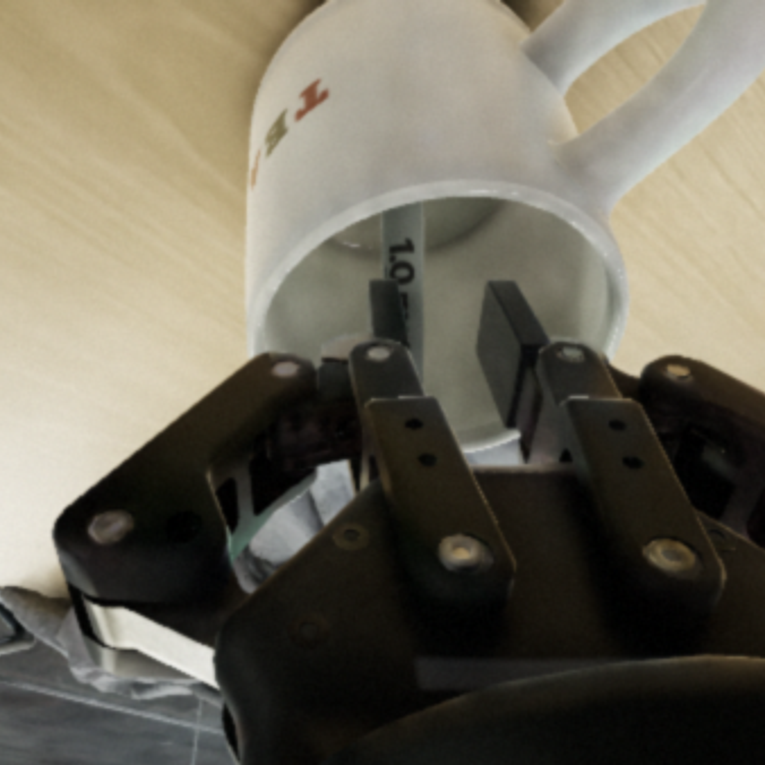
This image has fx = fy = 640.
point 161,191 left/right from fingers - left by 0.090 metres
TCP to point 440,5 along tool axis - 0.041 metres
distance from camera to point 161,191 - 0.236 metres
